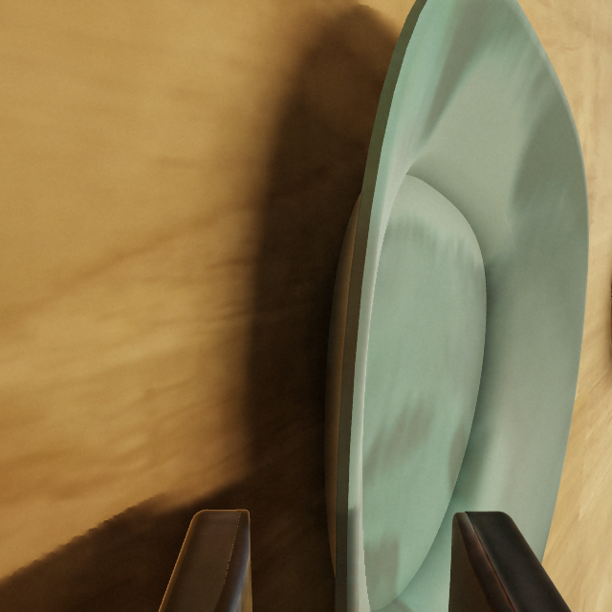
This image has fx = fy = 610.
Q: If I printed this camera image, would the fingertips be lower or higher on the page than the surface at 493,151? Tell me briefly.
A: In the camera image, the fingertips appear lower than the surface at 493,151.
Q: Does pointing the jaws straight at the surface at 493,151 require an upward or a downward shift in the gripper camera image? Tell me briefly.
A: Shift up.
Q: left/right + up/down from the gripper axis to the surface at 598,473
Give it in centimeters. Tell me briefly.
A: Move the gripper 15.9 centimetres right and 10.7 centimetres down.
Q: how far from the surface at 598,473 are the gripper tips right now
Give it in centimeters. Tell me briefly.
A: Roughly 31.1 centimetres.
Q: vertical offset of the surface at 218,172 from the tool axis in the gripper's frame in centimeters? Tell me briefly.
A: Roughly 5.4 centimetres up.
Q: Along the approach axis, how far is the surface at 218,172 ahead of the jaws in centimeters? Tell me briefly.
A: Roughly 1.6 centimetres ahead of the tips.
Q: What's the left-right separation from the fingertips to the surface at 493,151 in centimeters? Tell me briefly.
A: Close to 3.5 centimetres right.
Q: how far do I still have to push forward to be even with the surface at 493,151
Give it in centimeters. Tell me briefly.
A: Around 6.2 centimetres to go.
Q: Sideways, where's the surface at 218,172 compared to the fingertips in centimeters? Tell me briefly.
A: From here, 1.9 centimetres left.
